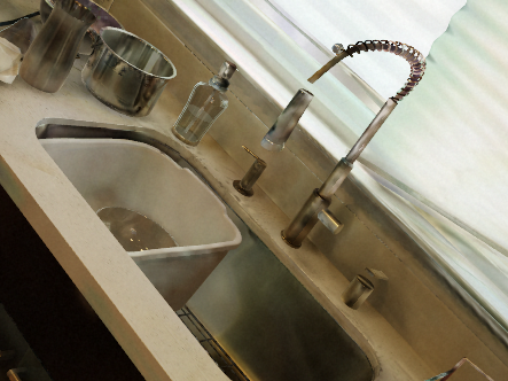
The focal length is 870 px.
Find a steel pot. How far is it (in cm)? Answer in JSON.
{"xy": [132, 90], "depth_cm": 170.1}
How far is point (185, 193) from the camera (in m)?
1.747
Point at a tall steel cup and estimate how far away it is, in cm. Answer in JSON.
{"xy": [49, 49], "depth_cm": 157.1}
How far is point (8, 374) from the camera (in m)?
1.333
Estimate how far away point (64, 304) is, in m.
1.302
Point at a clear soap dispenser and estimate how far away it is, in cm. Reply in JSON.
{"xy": [198, 121], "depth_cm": 175.9}
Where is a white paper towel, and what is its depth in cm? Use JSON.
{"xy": [0, 54], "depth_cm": 154.8}
